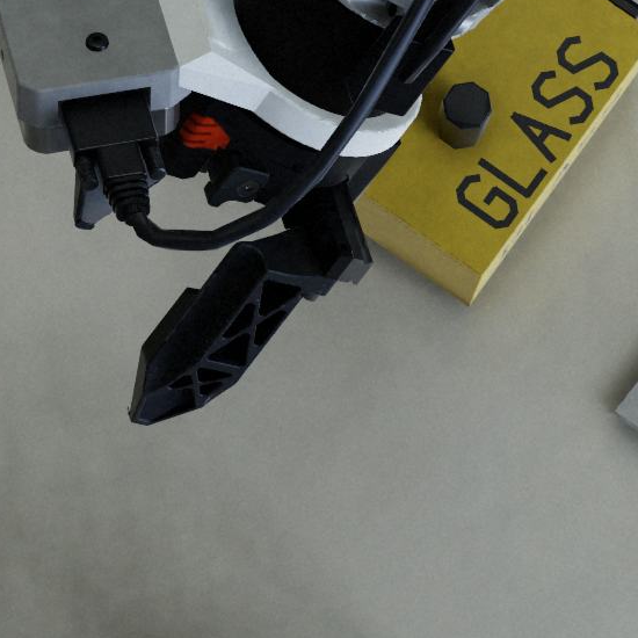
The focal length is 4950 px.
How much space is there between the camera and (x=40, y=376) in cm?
153.2

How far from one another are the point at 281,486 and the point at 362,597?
0.043m

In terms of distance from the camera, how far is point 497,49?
1503 millimetres

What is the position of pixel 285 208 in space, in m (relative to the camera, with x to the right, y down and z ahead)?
(-0.008, -0.028, 1.247)

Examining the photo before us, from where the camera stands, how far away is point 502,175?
1.496 metres

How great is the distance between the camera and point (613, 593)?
5.013ft

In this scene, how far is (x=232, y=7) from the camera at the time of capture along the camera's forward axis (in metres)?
1.312

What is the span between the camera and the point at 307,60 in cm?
129.7

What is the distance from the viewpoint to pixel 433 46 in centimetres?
127.5

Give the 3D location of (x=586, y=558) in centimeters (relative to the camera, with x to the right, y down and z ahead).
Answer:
(8.3, 7.4, 153.0)

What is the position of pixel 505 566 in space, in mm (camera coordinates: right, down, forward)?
(57, 76, 1528)

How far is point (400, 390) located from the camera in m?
1.536

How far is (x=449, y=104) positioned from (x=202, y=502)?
5.99 inches

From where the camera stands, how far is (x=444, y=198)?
149.4 cm
